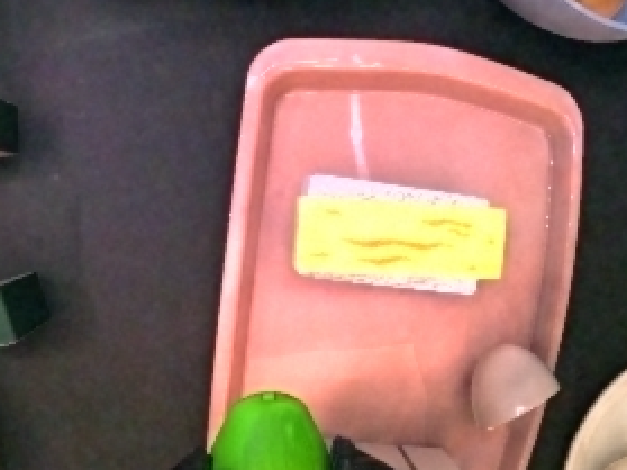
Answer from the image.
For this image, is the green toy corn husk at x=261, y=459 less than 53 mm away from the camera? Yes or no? No
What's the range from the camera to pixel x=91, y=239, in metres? 0.191 m
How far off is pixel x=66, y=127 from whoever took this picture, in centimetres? 18.6 cm
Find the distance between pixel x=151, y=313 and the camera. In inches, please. 7.8 in
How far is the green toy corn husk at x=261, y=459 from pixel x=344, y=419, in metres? 0.105 m
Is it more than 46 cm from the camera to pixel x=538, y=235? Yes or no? No
